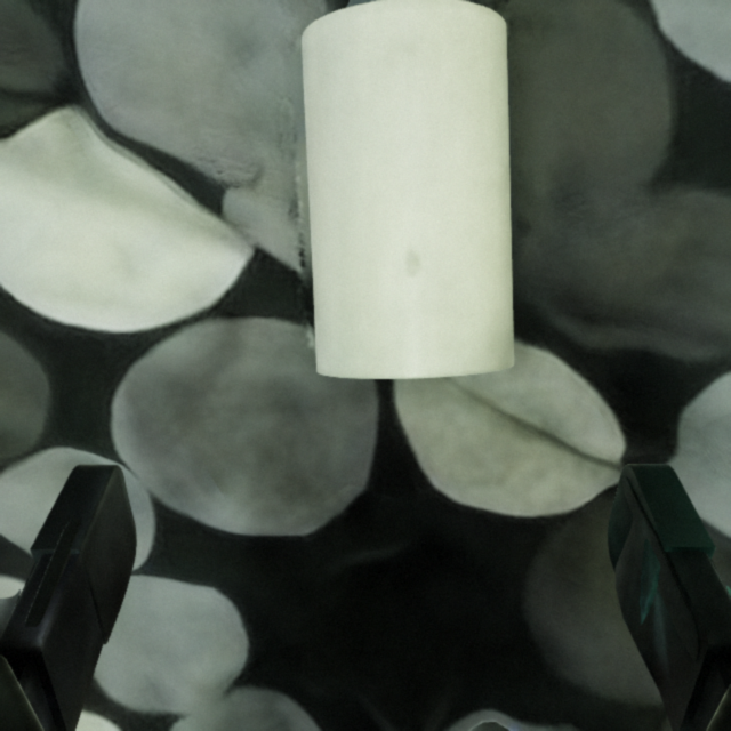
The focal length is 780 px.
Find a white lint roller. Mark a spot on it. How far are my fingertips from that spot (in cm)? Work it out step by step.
Where the fingertips would meet: at (371, 450), depth ~ 14.6 cm
White lint roller: at (390, 254), depth ~ 21.0 cm
Forward = object depth - fingertip depth = 21.0 - 14.6 = 6.4 cm
Right of the fingertips ~ 0.5 cm
Down from the fingertips ~ -4.6 cm
Distance = sqrt(forward**2 + right**2 + down**2) = sqrt(6.4**2 + 0.5**2 + (-4.6)**2) = 7.9 cm
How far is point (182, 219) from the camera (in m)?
0.255
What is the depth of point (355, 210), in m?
0.213
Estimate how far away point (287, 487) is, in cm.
25.4
